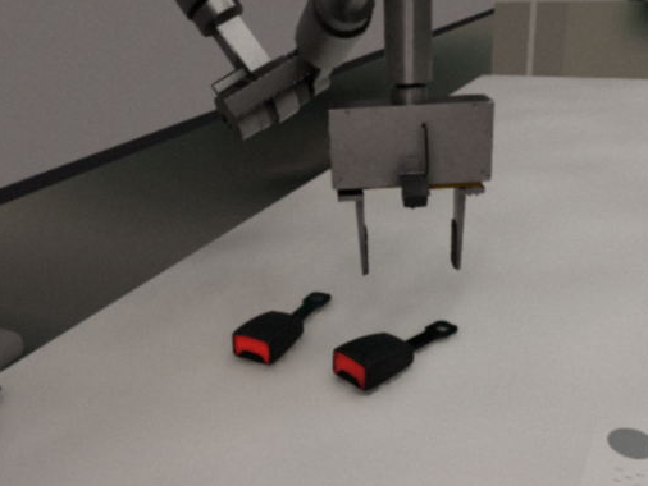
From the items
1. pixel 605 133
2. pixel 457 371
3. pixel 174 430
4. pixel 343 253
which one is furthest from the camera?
pixel 605 133

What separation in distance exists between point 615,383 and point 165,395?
1.440 ft

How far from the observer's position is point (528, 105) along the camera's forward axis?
1.72 meters

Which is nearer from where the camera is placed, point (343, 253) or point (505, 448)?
point (505, 448)

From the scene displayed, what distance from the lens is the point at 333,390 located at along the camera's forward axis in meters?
0.66

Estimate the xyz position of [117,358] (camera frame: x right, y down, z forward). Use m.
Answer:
(-0.224, 0.126, 0.740)

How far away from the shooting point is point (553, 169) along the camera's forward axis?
124.3cm

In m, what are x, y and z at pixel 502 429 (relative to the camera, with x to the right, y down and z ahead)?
(0.159, 0.165, 0.594)

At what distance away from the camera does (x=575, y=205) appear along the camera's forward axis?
3.523ft

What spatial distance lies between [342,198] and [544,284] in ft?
1.00

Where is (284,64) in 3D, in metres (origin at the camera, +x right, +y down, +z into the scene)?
(-0.049, -0.227, 0.866)

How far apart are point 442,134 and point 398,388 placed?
0.839 ft

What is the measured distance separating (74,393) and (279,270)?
0.32m

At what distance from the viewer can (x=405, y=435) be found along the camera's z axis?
595 mm

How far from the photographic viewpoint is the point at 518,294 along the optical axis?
81.6cm

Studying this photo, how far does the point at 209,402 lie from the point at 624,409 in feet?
1.27

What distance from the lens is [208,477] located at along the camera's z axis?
563mm

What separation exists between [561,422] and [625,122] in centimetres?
112.7

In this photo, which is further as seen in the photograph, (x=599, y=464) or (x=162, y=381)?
(x=162, y=381)

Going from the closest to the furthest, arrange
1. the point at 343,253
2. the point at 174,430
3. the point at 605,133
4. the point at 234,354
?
1. the point at 174,430
2. the point at 234,354
3. the point at 343,253
4. the point at 605,133

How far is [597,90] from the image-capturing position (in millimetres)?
1844

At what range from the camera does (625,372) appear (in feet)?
2.16

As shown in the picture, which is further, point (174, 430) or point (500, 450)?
point (174, 430)
